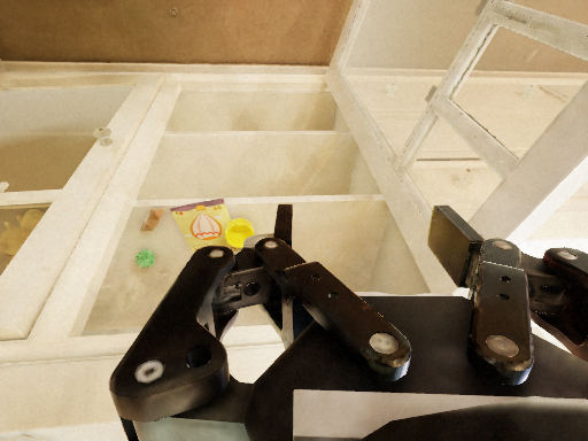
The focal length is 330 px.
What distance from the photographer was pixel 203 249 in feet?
0.379

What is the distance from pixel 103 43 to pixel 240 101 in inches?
17.37

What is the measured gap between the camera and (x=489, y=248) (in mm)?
116

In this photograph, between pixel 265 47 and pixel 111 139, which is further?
pixel 265 47

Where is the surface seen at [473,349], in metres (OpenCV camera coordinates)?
(0.039, 0.028, 0.072)

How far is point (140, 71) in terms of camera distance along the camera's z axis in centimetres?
108.4

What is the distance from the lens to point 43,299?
1.389ft

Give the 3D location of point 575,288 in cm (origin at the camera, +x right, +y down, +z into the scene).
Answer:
(9.8, 2.4, 11.6)

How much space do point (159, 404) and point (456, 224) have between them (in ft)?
0.405

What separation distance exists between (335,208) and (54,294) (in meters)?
0.478

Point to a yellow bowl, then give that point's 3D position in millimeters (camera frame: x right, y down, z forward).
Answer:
(238, 232), at (-113, 25, 681)

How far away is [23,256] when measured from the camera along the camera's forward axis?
1.498ft

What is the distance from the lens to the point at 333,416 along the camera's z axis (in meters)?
0.061

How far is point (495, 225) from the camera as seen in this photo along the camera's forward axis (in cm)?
37.4

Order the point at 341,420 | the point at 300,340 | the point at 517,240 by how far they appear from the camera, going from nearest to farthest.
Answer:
the point at 341,420
the point at 300,340
the point at 517,240

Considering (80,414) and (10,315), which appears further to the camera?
(10,315)

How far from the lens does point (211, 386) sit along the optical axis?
71mm

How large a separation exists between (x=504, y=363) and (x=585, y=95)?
357 mm
